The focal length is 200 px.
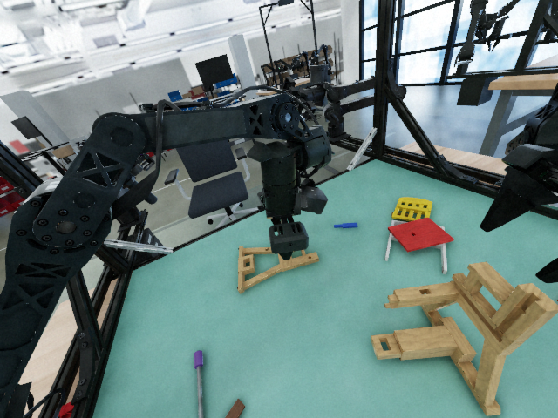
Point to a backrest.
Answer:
(421, 211)

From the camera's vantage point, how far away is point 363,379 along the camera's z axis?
0.264m

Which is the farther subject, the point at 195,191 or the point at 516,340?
the point at 195,191

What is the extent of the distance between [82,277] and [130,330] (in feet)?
0.462

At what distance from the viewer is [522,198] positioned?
0.230m

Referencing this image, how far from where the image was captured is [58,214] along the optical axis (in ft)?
0.507

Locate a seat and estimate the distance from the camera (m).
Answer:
(410, 243), 0.389 m

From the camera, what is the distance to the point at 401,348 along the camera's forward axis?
0.251 m

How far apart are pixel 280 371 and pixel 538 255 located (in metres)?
0.461

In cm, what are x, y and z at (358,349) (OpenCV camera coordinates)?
(11.6, 20.5, 29.0)

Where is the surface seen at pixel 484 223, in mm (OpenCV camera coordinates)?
(257, 18, 250)

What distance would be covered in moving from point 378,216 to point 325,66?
24.84 inches

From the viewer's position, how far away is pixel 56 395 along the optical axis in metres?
0.320

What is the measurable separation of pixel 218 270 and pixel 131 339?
0.654 ft

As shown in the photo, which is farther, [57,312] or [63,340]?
[57,312]

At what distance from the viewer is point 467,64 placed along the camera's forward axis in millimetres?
1260

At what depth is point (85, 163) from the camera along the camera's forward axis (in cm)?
20.9

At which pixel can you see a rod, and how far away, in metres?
[197, 354], 0.324 metres

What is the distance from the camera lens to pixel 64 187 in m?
0.152
